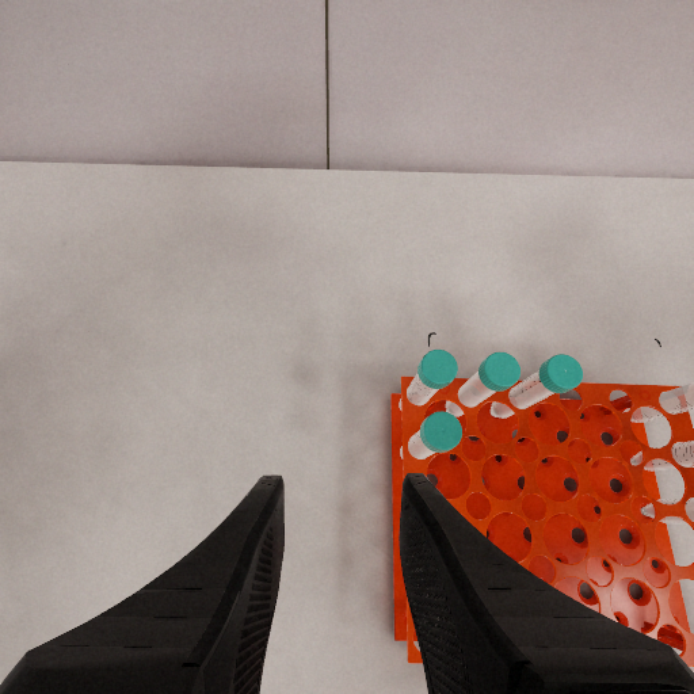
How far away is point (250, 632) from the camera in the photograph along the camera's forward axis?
75mm

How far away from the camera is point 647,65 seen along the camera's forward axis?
1.173 ft

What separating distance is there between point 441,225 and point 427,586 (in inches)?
15.07

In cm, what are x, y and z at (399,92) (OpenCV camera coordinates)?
(4.6, -22.6, 38.4)

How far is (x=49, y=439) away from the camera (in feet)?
1.101

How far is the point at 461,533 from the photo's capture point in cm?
8.4

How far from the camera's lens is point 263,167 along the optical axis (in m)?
0.460

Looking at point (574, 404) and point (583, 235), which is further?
point (583, 235)

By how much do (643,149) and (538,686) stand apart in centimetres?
53.3

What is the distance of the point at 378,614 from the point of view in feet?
0.997

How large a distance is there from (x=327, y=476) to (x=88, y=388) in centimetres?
20.7

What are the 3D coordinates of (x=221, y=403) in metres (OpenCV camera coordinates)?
(-0.102, 0.046, 0.352)

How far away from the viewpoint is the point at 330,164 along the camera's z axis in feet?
1.509

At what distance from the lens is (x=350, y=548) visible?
12.52 inches

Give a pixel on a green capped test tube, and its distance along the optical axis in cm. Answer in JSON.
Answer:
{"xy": [477, 392], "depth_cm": 27.1}

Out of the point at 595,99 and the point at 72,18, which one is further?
the point at 595,99

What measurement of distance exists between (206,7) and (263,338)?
25.3 centimetres

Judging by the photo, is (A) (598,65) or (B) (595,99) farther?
(B) (595,99)
